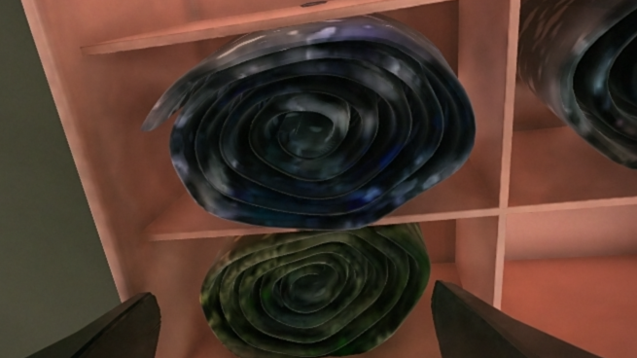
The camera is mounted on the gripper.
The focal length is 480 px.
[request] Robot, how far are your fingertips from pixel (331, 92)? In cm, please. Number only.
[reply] 5.7
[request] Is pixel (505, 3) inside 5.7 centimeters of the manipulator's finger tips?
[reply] No
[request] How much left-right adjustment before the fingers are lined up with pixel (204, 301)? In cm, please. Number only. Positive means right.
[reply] -3.0
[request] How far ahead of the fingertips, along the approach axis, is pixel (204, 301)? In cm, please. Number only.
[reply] 1.4
